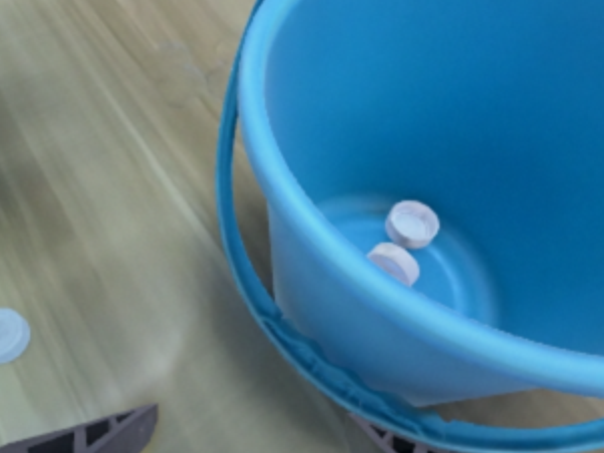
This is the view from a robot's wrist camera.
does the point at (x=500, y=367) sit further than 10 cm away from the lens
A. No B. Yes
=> B
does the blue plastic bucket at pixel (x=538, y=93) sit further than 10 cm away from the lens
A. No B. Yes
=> B
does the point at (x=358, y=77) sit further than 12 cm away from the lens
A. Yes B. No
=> A
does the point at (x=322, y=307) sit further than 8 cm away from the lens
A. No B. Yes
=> B
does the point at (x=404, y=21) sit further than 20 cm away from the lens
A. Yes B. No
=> A
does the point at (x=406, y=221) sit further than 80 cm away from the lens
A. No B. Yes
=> A
